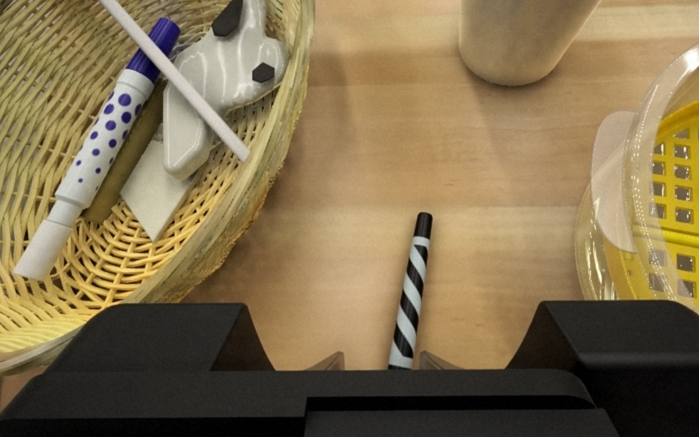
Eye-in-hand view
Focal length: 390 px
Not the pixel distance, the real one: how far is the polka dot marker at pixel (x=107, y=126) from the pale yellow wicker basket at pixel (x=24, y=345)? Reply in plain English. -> The segment joining the polka dot marker at pixel (x=107, y=126) and the pale yellow wicker basket at pixel (x=24, y=345) has a length of 10.0cm.
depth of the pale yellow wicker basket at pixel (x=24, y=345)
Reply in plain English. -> The z-distance from the camera to the pale yellow wicker basket at pixel (x=24, y=345) is 15.3cm.
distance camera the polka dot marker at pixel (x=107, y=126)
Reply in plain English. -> The scene depth at the polka dot marker at pixel (x=107, y=126) is 19.4cm.
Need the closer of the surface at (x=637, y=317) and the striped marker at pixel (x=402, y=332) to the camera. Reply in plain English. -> Of the surface at (x=637, y=317) and the striped marker at pixel (x=402, y=332), the shallower in depth is the surface at (x=637, y=317).
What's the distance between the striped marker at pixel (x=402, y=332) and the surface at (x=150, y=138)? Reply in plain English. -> The surface at (x=150, y=138) lies at a distance from the striped marker at pixel (x=402, y=332) of about 17.1cm.
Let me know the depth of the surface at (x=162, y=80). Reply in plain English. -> In this image, the depth of the surface at (x=162, y=80) is roughly 21.7cm.
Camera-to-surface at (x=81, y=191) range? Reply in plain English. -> In this image, the depth of the surface at (x=81, y=191) is roughly 18.7cm.
